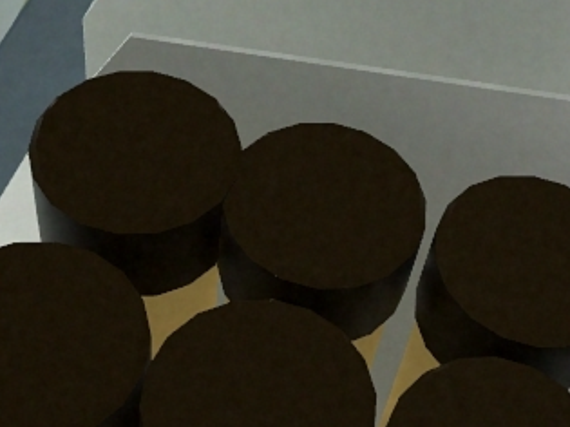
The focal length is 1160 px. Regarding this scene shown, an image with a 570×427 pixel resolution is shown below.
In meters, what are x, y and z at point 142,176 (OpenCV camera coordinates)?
(-0.021, -0.006, 0.176)

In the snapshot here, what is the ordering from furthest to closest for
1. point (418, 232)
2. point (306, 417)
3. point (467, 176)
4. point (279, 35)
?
point (279, 35) → point (467, 176) → point (418, 232) → point (306, 417)

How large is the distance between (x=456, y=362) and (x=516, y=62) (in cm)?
8.8

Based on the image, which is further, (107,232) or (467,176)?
(467,176)

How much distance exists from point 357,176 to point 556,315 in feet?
0.12

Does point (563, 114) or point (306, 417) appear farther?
point (563, 114)

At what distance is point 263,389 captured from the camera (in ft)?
0.52

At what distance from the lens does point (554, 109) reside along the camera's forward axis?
180 mm

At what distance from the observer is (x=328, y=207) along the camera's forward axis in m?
0.18

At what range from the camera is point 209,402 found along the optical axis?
157 mm

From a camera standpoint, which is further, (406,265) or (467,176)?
(467,176)

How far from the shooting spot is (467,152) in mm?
194

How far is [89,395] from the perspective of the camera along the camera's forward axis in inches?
6.10

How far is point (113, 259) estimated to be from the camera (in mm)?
177

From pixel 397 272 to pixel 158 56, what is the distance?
58mm

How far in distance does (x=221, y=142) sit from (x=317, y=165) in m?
0.01

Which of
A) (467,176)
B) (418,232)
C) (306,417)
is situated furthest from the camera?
(467,176)

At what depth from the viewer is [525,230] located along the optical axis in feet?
0.58

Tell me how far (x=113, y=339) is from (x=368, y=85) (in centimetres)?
6.0

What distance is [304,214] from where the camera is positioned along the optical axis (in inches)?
6.95

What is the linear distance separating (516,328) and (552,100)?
0.04 m

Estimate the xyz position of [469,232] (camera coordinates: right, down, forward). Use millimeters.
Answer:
(28, 3, 177)

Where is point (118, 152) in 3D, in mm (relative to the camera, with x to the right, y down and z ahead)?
(-25, -9, 178)
